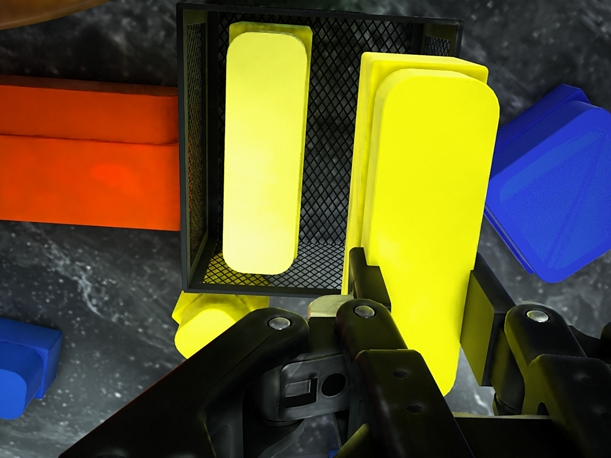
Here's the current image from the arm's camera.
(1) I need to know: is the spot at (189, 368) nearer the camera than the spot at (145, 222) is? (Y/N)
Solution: Y
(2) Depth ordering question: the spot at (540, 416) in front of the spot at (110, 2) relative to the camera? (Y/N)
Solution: Y
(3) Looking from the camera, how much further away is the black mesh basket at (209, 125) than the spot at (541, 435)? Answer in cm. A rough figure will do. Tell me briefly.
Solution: Around 18 cm, I think.
